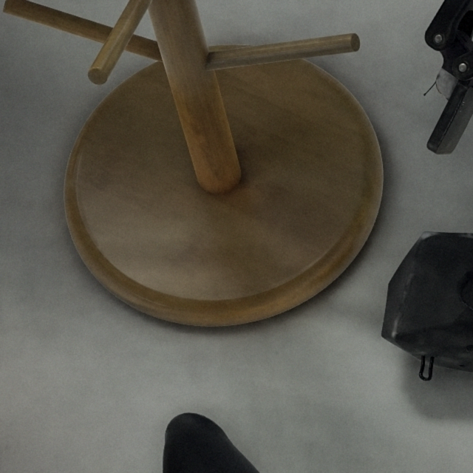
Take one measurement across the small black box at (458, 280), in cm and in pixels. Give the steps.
Actual size ≈ 6.9 cm
Edges: (443, 368), (467, 232)
Apparent size = √((467 − 443)² + (368 − 232)²) = 138 px
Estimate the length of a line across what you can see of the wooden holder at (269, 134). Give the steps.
Actual size ≈ 16.4 cm
Edges: (67, 163), (382, 163)
Apparent size = 382 − 67 = 315 px
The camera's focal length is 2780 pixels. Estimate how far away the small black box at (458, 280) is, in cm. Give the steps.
Depth = focal length × actual size ÷ apparent size = 2780 × 6.9 ÷ 138 = 139.0 cm
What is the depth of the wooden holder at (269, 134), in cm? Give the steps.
Depth = focal length × actual size ÷ apparent size = 2780 × 16.4 ÷ 315 = 144.7 cm
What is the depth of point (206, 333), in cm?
140.6
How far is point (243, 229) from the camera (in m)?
1.416
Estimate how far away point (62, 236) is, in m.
1.441
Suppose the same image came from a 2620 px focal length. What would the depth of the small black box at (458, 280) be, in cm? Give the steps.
Depth = focal length × actual size ÷ apparent size = 2620 × 6.9 ÷ 138 = 131.0 cm
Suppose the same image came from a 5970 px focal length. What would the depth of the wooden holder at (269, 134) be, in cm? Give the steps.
Depth = focal length × actual size ÷ apparent size = 5970 × 16.4 ÷ 315 = 310.8 cm
